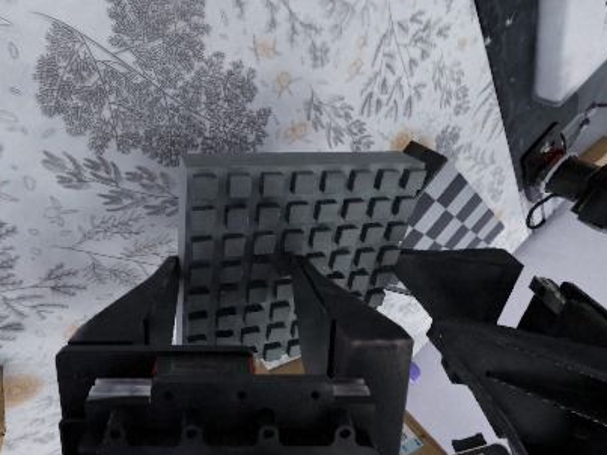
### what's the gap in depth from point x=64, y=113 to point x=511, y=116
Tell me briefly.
13.9 inches behind.

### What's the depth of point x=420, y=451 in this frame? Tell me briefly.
Roughly 19.8 inches from the viewpoint.

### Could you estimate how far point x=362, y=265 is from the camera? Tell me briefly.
The camera is 8.8 inches from point x=362, y=265.

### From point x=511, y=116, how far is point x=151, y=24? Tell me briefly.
Around 18.8 inches.

